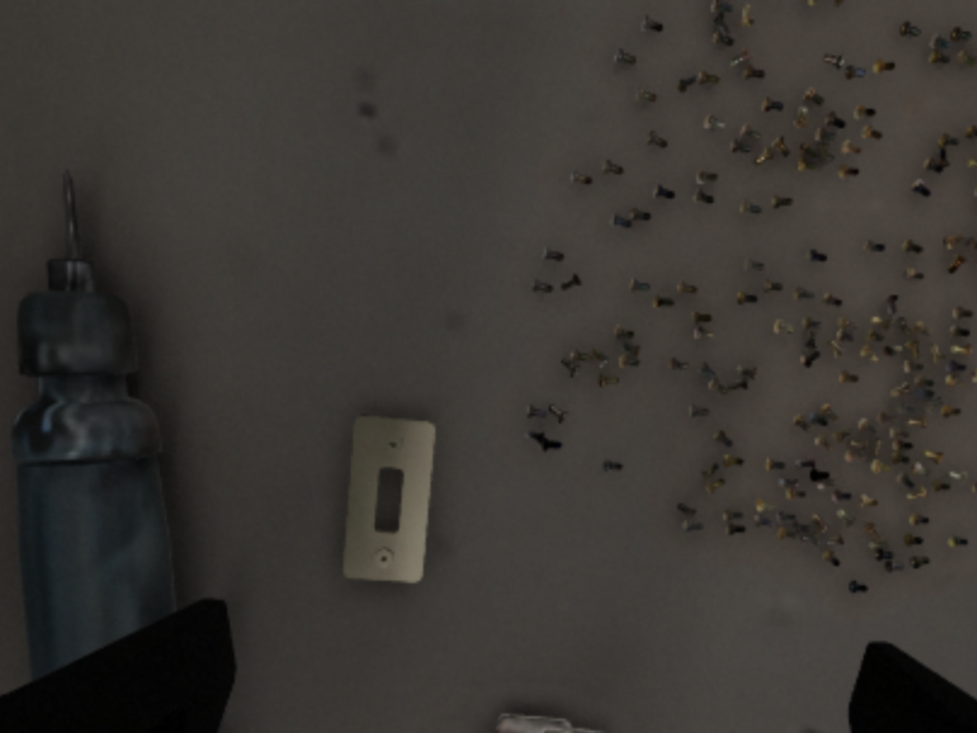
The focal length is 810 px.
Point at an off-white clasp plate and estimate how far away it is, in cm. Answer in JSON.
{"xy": [368, 552], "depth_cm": 23.2}
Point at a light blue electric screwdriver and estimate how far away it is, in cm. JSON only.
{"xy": [83, 422], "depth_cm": 19.3}
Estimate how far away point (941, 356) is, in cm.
24.6
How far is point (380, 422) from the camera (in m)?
0.227
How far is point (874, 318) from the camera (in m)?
0.243
